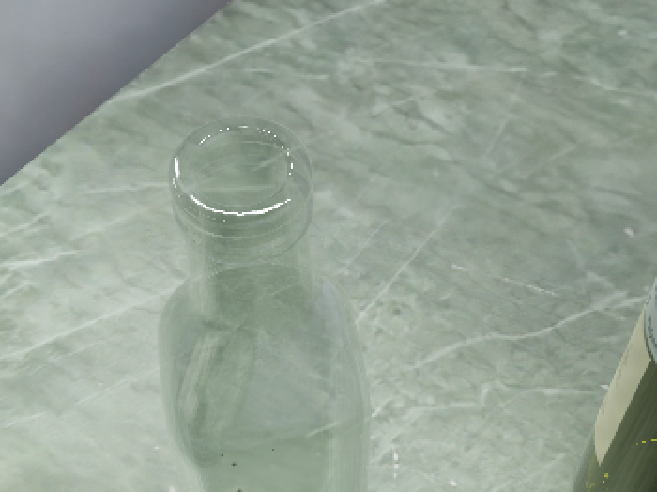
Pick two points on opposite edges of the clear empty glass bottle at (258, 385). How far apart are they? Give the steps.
Real size: about 5.2 cm
Edges: (161, 401), (365, 369)
Size in pixels = sqrt((365 - 161)^2 + (401 - 369)^2) = 206 px
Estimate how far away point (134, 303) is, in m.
0.522
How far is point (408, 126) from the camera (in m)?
0.572
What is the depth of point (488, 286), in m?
0.519
